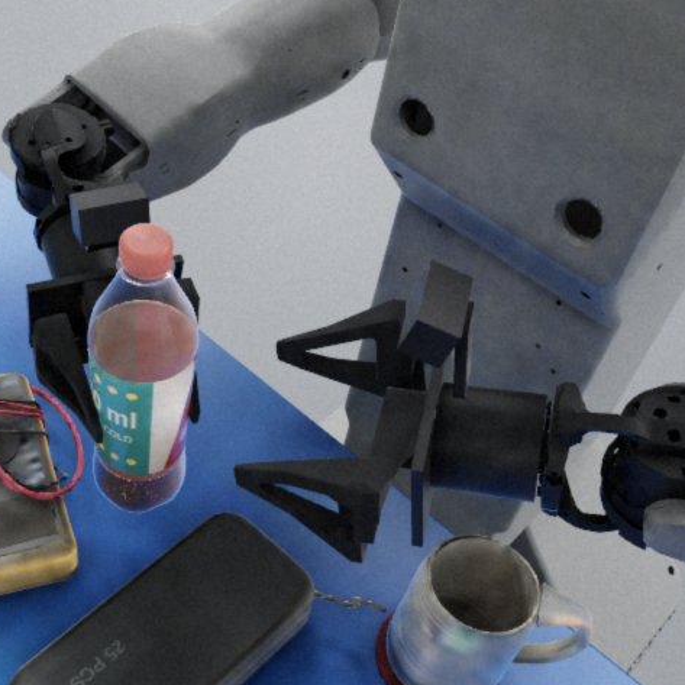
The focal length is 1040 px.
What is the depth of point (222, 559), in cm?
72.7
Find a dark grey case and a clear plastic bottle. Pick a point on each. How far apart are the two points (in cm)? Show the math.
Dark grey case: pixel (217, 608), depth ≈ 70.2 cm
Clear plastic bottle: pixel (151, 440), depth ≈ 62.9 cm
Offset in the image plane ≈ 12.5 cm
Depth offset = 70.2 − 62.9 = 7.3 cm
Straight-line distance = √(offset in the image plane² + depth offset²) = √(12.5² + 7.3²) = 14.5 cm
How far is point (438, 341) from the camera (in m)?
0.480
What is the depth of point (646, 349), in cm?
84.9
